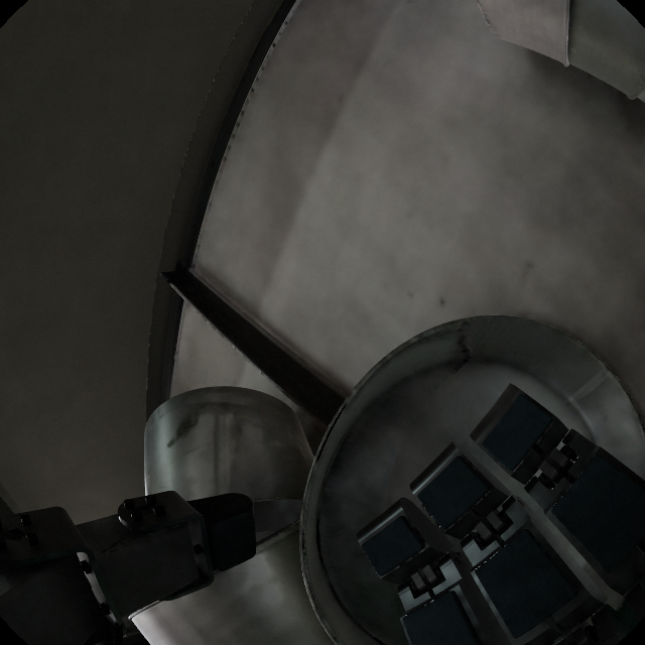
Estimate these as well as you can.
Operator: Calculate the distance from pixel (616, 446) to pixel (433, 541).
[A] 15 inches
[B] 8 inches
Robot: B
Operator: does pixel (616, 446) exceed 2 inches in distance from the camera
[A] Yes
[B] No
Robot: A
Operator: depth of pixel (158, 469)
[A] 5 inches
[B] 9 inches
Robot: B
Operator: Work out which of pixel (298, 615) and pixel (268, 425) is closer to the camera.
[A] pixel (268, 425)
[B] pixel (298, 615)
Robot: B
